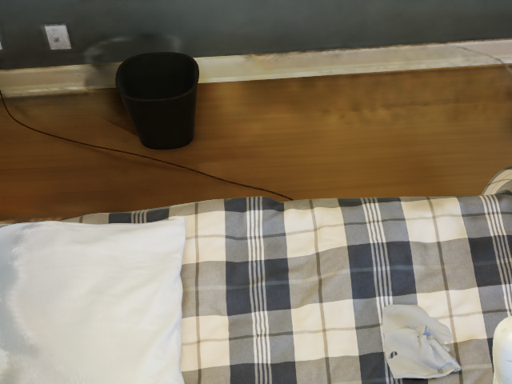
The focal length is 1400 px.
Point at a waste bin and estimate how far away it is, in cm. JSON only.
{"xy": [174, 98], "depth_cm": 444.4}
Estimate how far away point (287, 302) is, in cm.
349.4
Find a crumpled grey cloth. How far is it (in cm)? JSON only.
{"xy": [409, 342], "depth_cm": 336.9}
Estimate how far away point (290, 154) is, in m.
4.634
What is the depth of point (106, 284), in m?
3.417
